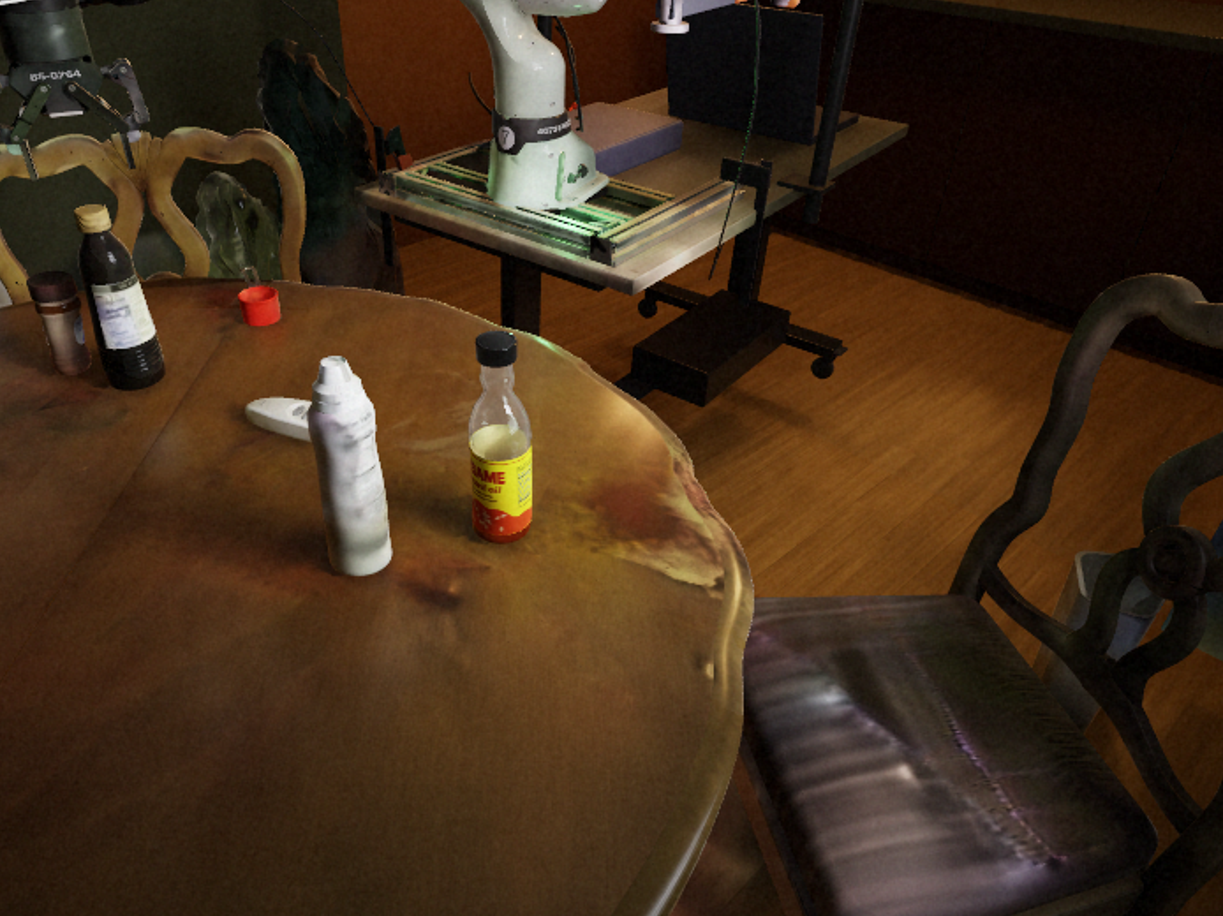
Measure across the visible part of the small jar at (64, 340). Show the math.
True size ≈ 9.3 cm
Opposite edges: (57, 301), (71, 374)
Size in the image = √((71 - 57)² + (374 - 301)²) = 74 px
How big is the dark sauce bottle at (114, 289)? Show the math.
True size ≈ 18.4 cm
Opposite edges: (100, 231), (139, 389)
Size in the image = √((139 - 100)² + (389 - 231)²) = 163 px
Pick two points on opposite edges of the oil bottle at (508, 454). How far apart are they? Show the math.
True size ≈ 5.4 cm
Opposite edges: (470, 454), (532, 454)
Size in the image = 532 - 470 = 62 px
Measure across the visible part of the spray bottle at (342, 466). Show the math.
True size ≈ 5.1 cm
Opposite edges: (317, 470), (378, 461)
Size in the image = √((378 - 317)² + (470 - 461)²) = 62 px
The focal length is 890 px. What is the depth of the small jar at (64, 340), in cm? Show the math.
Distance from the camera = focal length · true size / size in the image = 890 · 9.3 / 74 = 111.9 cm
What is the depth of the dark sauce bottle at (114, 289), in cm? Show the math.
Distance from the camera = focal length · true size / size in the image = 890 · 18.4 / 163 = 100.5 cm
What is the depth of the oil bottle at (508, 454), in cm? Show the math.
Distance from the camera = focal length · true size / size in the image = 890 · 5.4 / 62 = 77.5 cm
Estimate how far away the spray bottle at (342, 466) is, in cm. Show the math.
Distance from the camera = focal length · true size / size in the image = 890 · 5.1 / 62 = 73.2 cm
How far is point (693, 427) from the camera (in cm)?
238.3
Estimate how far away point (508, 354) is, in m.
0.731
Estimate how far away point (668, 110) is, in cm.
206.3
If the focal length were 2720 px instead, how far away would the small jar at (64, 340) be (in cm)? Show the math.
Distance from the camera = focal length · true size / size in the image = 2720 · 9.3 / 74 = 341.8 cm
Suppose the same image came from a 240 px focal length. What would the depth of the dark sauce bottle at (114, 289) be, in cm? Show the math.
Distance from the camera = focal length · true size / size in the image = 240 · 18.4 / 163 = 27.1 cm
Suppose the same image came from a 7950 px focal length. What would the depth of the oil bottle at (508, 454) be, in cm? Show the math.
Distance from the camera = focal length · true size / size in the image = 7950 · 5.4 / 62 = 692.4 cm
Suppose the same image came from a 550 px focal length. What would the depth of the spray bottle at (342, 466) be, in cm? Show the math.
Distance from the camera = focal length · true size / size in the image = 550 · 5.1 / 62 = 45.2 cm
